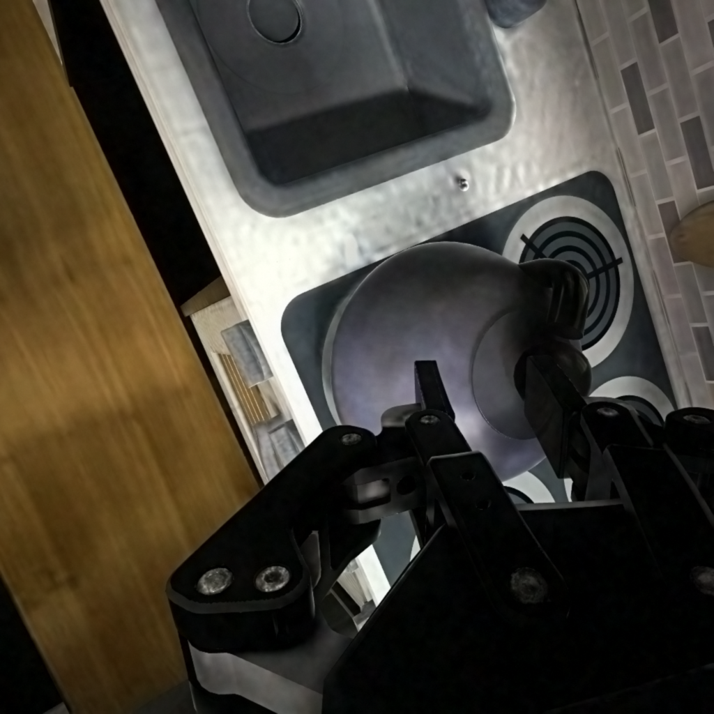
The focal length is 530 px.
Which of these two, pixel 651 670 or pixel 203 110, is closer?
pixel 651 670

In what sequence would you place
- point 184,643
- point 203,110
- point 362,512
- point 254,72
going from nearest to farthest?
point 184,643, point 362,512, point 203,110, point 254,72

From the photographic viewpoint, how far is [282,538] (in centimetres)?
9.1

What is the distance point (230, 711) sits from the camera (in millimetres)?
85

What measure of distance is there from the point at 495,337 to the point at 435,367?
0.069 m

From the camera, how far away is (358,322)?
24.8 centimetres

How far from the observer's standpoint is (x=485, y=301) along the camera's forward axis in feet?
0.744

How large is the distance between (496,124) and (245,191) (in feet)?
0.535

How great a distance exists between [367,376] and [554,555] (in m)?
0.158

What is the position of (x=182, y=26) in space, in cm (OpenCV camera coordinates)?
(-8.2, -15.5, 25.0)

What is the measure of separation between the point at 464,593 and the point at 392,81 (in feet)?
1.229

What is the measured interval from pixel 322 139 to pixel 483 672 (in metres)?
0.345

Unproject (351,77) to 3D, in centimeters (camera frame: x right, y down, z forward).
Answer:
(-0.4, -19.0, 36.2)

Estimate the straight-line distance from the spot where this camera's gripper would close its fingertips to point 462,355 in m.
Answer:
0.049

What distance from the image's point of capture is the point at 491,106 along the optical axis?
12.70 inches

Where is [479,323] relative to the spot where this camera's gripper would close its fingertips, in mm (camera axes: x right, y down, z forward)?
(12, -23, 51)

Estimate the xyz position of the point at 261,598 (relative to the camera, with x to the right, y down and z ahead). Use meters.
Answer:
(-0.014, 0.036, 0.078)

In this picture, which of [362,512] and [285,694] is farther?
[362,512]

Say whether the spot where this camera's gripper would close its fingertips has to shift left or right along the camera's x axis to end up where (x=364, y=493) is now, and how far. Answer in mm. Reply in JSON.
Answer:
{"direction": "left", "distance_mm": 38}

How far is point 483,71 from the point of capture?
1.049 ft

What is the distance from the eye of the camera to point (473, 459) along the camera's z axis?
4.05 inches

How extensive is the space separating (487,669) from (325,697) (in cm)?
2.2

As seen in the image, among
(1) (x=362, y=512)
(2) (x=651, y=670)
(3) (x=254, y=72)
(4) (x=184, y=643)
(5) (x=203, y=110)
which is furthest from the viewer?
(3) (x=254, y=72)

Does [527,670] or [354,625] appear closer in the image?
[527,670]

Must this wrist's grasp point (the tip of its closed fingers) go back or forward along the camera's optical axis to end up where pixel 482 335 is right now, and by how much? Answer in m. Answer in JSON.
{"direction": "forward", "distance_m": 0.050}

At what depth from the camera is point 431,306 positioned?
228 mm

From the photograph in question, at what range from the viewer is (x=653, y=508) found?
3.38 inches
